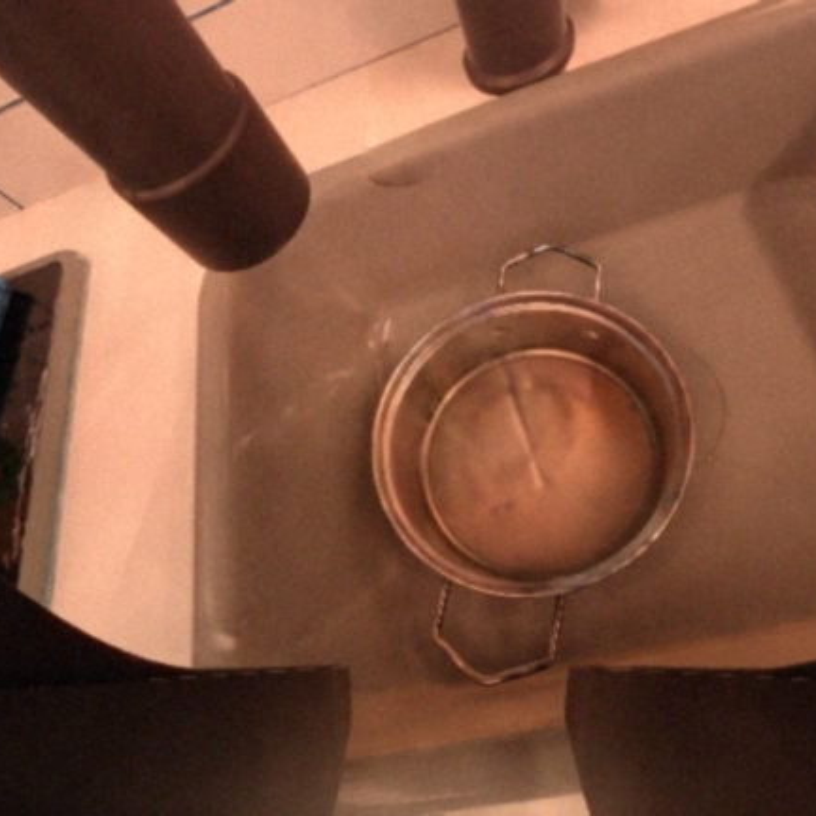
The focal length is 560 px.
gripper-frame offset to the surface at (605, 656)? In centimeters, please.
The gripper should go 4.7 centimeters right, 4.6 centimeters down and 6.0 centimeters forward.

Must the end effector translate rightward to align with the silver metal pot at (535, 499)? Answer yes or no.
yes

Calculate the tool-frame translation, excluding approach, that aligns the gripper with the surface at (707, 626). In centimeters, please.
To line the gripper up with the surface at (707, 626) in its own frame, it should move 7.6 centimeters right and 3.5 centimeters down.

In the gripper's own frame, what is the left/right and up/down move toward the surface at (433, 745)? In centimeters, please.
Aligning the claw with the surface at (433, 745) in the end effector's frame takes 0.5 centimeters left and 2.3 centimeters down.

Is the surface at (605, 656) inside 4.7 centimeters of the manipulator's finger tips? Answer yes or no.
no

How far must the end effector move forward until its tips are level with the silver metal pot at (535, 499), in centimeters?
9.6 centimeters from the fingertips.

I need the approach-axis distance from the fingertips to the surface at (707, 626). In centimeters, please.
Looks like 6.0 centimeters.

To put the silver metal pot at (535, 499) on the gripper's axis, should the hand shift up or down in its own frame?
Move down.

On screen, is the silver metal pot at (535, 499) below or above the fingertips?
The silver metal pot at (535, 499) appears above the fingertips in the picture.

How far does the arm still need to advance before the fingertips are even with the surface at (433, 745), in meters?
Roughly 0.009 meters.

